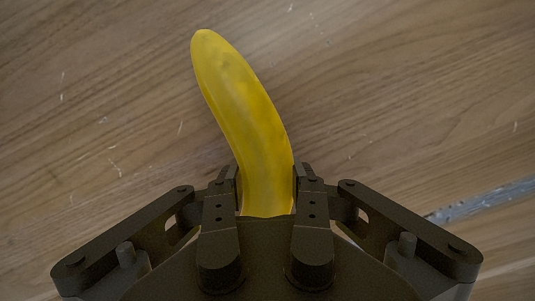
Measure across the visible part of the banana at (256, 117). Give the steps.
Real size ≈ 3.5 cm
Endpoints: (221, 129), (277, 111)
Size in pixels = √((277 − 221)² + (129 − 111)²) = 59 px
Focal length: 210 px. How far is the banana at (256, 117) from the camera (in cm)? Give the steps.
Depth = focal length × real size ÷ size in pixels = 210 × 3.5 ÷ 59 = 12.5 cm
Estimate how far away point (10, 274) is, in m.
0.232
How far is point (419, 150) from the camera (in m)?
0.191
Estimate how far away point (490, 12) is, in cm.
15.8
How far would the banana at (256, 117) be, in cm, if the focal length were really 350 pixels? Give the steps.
Depth = focal length × real size ÷ size in pixels = 350 × 3.5 ÷ 59 = 20.8 cm
